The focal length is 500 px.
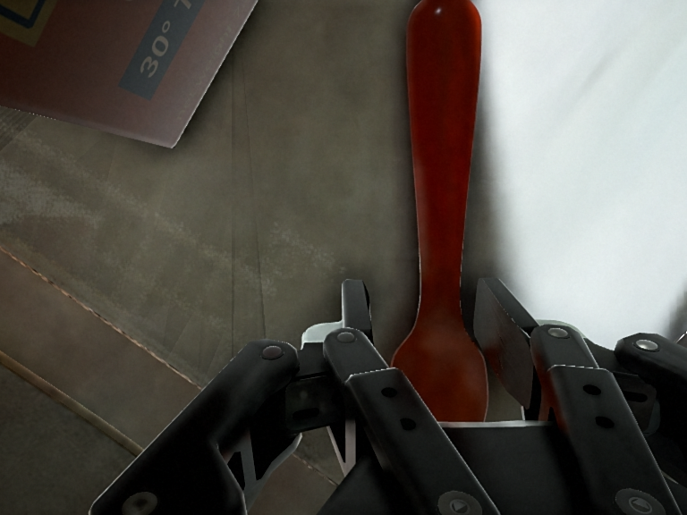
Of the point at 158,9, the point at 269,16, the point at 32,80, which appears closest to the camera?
the point at 32,80

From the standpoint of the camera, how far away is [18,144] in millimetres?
169

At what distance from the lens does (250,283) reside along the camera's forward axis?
174 millimetres

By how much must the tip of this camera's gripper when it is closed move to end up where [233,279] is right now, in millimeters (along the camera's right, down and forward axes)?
(-65, -7, 2)

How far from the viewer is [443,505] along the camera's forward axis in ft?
0.233

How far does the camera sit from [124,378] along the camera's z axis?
0.541 ft

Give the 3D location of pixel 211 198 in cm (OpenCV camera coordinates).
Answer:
(-4.6, -2.0, 17.1)

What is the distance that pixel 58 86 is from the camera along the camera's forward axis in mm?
92

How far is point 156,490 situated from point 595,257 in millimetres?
153

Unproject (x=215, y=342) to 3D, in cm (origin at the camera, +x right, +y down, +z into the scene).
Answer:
(-4.7, 3.1, 17.7)

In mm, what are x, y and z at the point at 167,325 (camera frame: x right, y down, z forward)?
(-64, 24, 176)

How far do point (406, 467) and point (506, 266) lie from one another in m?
0.109

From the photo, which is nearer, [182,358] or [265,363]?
[265,363]

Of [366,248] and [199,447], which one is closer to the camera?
[199,447]

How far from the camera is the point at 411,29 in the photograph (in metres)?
0.159

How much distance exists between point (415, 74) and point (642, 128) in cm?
7.6

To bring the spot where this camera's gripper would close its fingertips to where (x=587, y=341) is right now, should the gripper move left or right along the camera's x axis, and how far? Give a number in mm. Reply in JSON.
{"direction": "right", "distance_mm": 38}

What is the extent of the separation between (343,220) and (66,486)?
0.373 feet

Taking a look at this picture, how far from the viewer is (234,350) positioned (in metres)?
0.177

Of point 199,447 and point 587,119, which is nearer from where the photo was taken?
point 199,447

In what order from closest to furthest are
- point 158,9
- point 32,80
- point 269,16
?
point 32,80 → point 158,9 → point 269,16

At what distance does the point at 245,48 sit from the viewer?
0.164m

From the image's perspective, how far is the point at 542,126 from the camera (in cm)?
16.7

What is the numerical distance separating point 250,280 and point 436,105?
8.5cm

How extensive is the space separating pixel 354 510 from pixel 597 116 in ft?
0.482

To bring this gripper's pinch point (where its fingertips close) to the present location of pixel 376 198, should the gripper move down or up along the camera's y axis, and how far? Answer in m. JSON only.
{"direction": "up", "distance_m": 0.035}

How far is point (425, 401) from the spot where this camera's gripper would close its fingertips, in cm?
3.6
